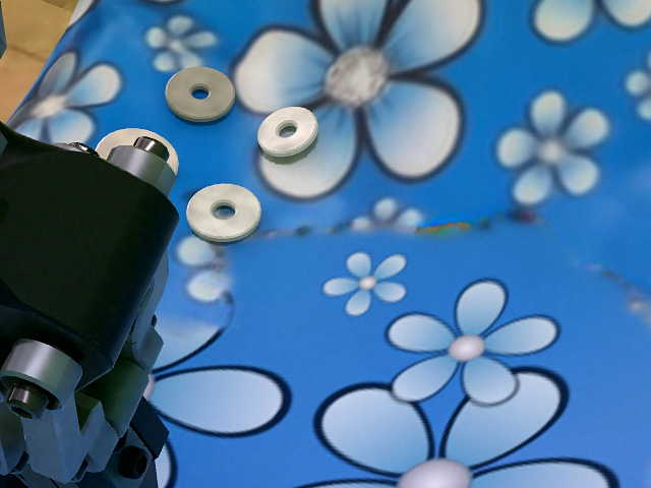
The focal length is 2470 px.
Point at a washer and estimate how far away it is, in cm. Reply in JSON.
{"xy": [187, 81], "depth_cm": 56.6}
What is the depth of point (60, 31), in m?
1.034
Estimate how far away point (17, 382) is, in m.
0.332
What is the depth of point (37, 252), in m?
0.323
